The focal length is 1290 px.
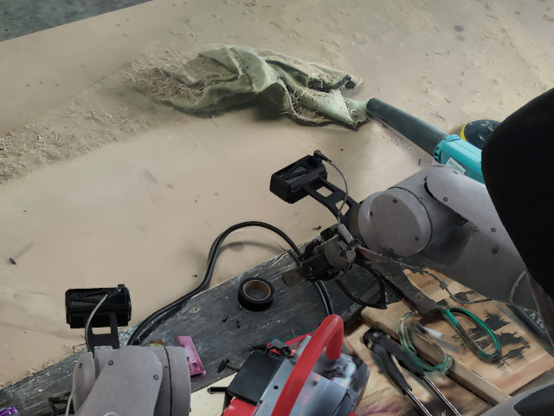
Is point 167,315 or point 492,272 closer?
point 492,272

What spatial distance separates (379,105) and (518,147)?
1165 mm

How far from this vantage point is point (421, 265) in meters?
1.812

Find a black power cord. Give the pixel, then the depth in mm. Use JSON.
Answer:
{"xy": [175, 302], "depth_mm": 1686}

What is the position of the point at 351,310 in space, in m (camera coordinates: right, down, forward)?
(0.099, 0.136, 1.699)

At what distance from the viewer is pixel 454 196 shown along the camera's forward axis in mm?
1383

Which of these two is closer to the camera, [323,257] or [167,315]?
[323,257]

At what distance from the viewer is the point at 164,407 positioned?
117.1 centimetres

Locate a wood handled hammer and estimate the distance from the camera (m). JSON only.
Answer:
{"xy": [463, 376], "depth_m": 1.654}

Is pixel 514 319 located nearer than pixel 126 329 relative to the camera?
No

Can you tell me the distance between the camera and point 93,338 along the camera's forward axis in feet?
4.299

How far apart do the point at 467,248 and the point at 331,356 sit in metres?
0.262

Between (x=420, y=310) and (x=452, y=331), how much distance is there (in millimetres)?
51

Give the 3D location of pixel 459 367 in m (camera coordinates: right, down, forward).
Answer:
(0.236, 0.207, 1.663)

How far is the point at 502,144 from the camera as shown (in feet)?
2.864

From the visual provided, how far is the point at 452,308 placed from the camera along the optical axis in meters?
1.741

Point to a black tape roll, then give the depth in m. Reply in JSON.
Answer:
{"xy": [245, 285], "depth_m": 1.716}

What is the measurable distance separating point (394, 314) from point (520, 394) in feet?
2.286

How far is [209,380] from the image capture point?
161.0cm

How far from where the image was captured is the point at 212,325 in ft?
5.505
